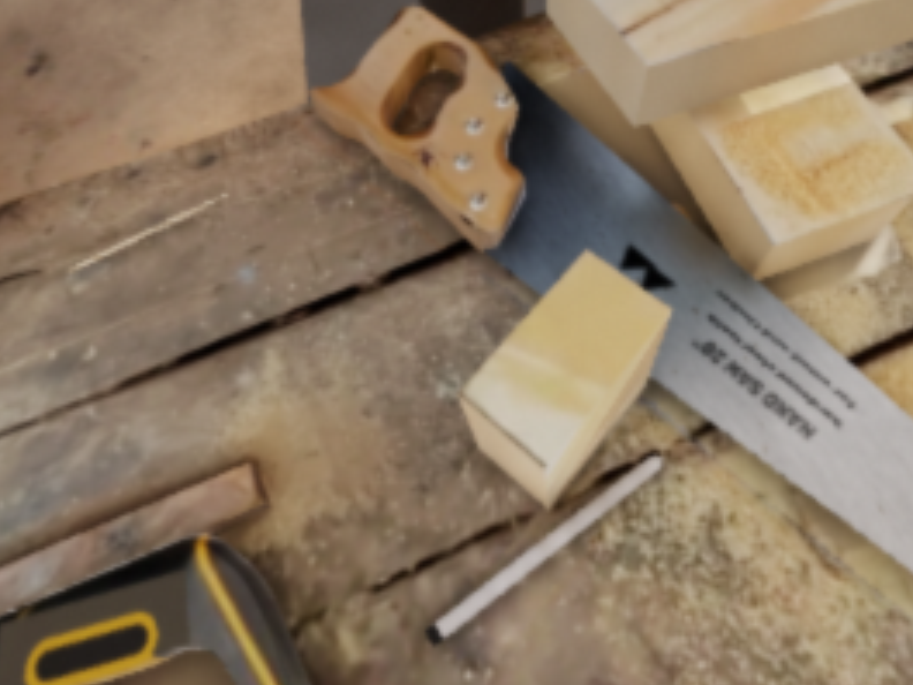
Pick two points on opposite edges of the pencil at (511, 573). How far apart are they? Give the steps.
True size ≈ 13.5 cm
Edges: (429, 639), (660, 456)
Apparent size = sqrt((660 - 429)^2 + (639 - 456)^2) = 295 px
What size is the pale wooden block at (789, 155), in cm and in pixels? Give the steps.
True size ≈ 10.1 cm
Edges: (765, 87), (826, 255)
Apparent size = sqrt((826 - 765)^2 + (255 - 87)^2) = 179 px
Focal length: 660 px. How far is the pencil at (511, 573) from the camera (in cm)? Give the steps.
Distance = focal length * true size / apparent size = 660 * 13.5 / 295 = 30.2 cm
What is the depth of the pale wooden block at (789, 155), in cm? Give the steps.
Distance = focal length * true size / apparent size = 660 * 10.1 / 179 = 37.2 cm
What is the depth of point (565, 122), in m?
0.41
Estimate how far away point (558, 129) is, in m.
0.41
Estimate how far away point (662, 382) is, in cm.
33.8
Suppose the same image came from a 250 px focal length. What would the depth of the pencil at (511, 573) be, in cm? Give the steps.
Distance = focal length * true size / apparent size = 250 * 13.5 / 295 = 11.4 cm
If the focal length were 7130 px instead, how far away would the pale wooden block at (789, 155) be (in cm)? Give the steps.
Distance = focal length * true size / apparent size = 7130 * 10.1 / 179 = 402.3 cm
